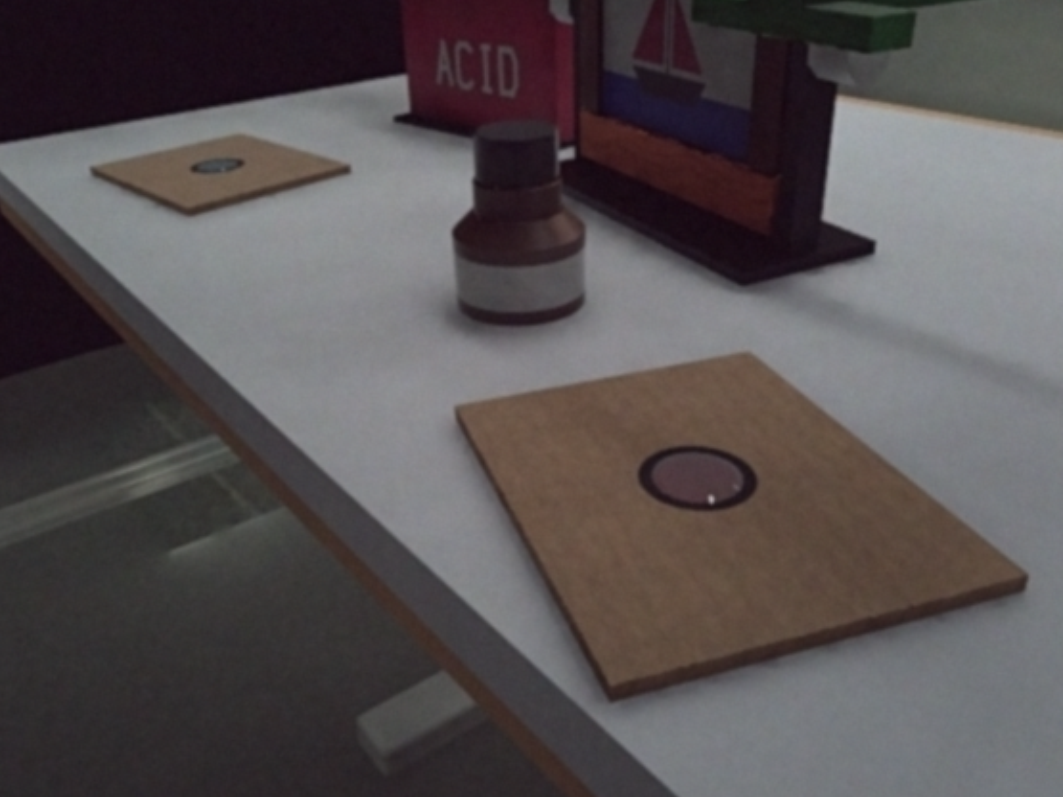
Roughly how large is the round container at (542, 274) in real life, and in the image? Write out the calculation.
Real size ≈ 5.0 cm
Endpoints: (519, 190), (519, 325)
Size in pixels = 325 − 190 = 135 px
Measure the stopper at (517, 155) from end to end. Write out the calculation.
Real size ≈ 3.2 cm
Endpoints: (473, 155), (559, 155)
Size in pixels = 559 − 473 = 86 px
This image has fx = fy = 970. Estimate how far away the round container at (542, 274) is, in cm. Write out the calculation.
Distance from the camera = focal length × real size ÷ size in pixels = 970 × 5.0 ÷ 135 = 35.9 cm
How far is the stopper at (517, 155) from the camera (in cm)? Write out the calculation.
Distance from the camera = focal length × real size ÷ size in pixels = 970 × 3.2 ÷ 86 = 36.1 cm
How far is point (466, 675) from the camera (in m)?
0.256
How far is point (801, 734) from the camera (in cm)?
19.3
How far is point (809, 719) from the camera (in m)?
0.196
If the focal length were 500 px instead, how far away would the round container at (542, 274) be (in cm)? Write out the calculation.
Distance from the camera = focal length × real size ÷ size in pixels = 500 × 5.0 ÷ 135 = 18.5 cm
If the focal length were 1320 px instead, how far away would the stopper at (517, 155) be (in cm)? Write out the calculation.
Distance from the camera = focal length × real size ÷ size in pixels = 1320 × 3.2 ÷ 86 = 49.1 cm
